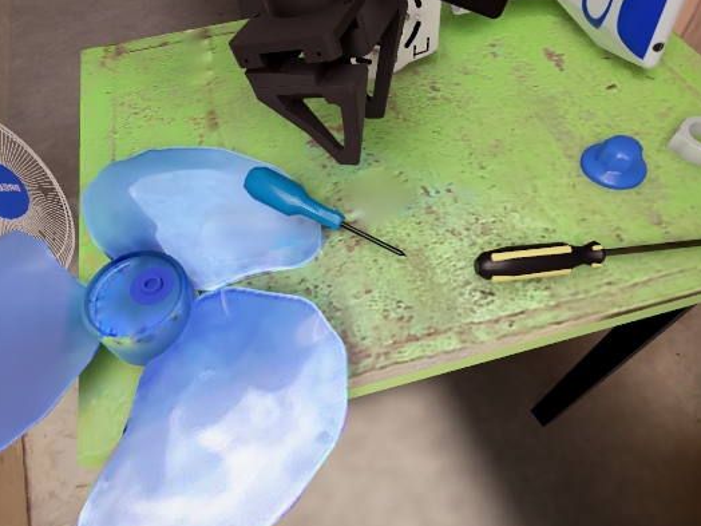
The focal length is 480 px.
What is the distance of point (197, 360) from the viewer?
33.2cm

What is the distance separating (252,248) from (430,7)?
302 mm

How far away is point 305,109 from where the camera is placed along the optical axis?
0.299 meters

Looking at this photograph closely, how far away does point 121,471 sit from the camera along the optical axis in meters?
0.304

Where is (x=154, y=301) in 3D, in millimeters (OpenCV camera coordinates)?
(-137, 27, 332)

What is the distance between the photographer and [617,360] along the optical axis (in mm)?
651

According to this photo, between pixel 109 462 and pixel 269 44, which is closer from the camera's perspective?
pixel 269 44

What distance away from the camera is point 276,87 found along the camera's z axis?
0.269 meters

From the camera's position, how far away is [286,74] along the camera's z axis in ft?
0.852

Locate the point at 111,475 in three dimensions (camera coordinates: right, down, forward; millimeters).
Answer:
(-154, 137, 304)

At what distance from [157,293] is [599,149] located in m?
0.395

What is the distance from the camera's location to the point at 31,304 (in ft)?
1.176

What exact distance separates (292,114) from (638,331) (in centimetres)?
51.7

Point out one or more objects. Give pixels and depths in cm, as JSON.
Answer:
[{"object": "blue handled screwdriver", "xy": [282, 193], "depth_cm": 39.9}, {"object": "blue fan blade", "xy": [212, 432], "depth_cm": 30.9}, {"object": "blue spinner cap", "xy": [628, 163], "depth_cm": 42.4}]

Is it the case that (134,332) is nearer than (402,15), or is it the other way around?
(402,15)

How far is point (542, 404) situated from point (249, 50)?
32.79 inches

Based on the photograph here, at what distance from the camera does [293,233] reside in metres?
0.411

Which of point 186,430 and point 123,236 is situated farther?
point 123,236
